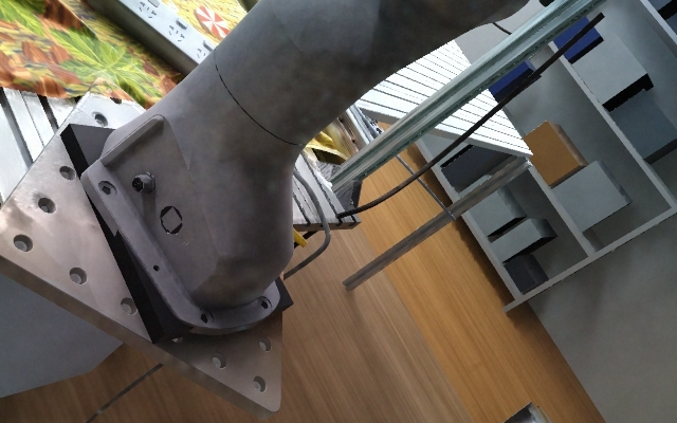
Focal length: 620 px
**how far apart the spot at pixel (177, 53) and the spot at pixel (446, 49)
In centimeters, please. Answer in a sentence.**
The segment joining the spot at pixel (177, 53) and the spot at pixel (446, 49) has a length of 131.8 centimetres.

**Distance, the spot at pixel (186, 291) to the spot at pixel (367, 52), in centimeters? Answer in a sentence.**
The spot at pixel (186, 291) and the spot at pixel (367, 52) are 23.9 centimetres apart.

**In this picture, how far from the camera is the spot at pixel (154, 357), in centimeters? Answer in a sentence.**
The spot at pixel (154, 357) lies at roughly 49.3 centimetres from the camera.

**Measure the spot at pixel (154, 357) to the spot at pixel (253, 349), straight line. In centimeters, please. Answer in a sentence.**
As the crow flies, the spot at pixel (154, 357) to the spot at pixel (253, 349) is 9.9 centimetres.

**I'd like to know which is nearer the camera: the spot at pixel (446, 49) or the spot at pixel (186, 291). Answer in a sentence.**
Weighing the spot at pixel (446, 49) against the spot at pixel (186, 291) for camera distance, the nearer is the spot at pixel (186, 291).

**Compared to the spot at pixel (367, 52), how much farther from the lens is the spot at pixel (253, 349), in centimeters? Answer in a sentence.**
The additional distance from the camera to the spot at pixel (253, 349), beyond the spot at pixel (367, 52), is 9.8 centimetres.

